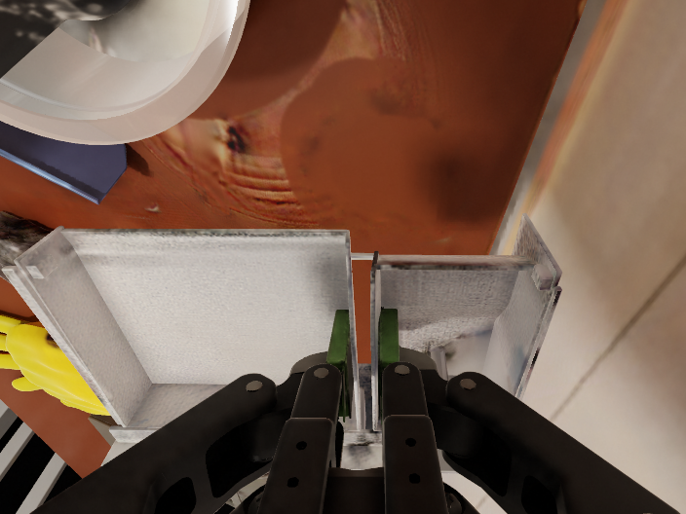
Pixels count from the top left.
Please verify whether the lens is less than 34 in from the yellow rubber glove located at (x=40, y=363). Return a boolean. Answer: true
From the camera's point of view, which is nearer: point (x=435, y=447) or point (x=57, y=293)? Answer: point (x=435, y=447)
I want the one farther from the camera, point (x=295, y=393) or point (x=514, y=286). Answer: point (x=514, y=286)
